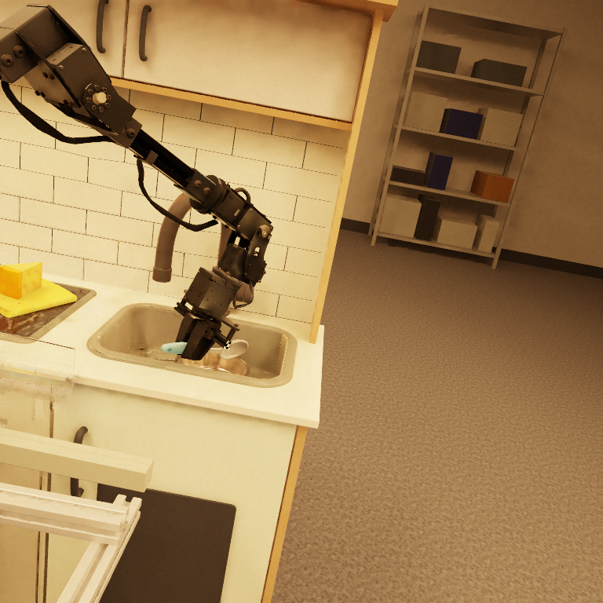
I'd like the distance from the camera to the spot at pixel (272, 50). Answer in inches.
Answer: 27.2 inches
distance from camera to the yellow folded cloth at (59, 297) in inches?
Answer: 29.1 inches
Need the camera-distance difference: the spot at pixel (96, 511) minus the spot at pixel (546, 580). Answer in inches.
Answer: -36.2 inches
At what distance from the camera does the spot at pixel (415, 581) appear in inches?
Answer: 49.5 inches
